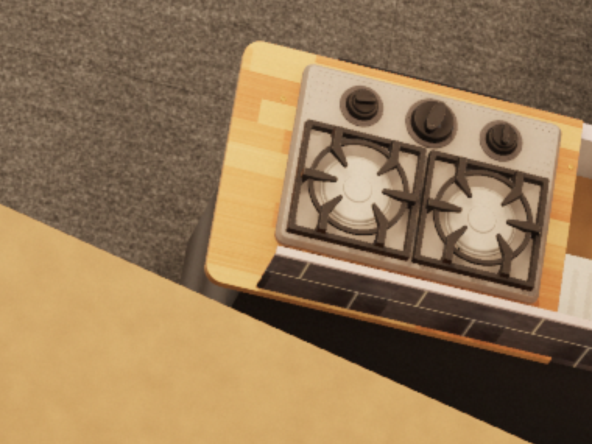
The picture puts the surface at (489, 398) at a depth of 4.32 meters.
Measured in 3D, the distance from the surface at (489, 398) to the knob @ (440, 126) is 0.32 meters.
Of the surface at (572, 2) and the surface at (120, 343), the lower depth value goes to the surface at (120, 343).
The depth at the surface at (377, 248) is 4.15 meters.
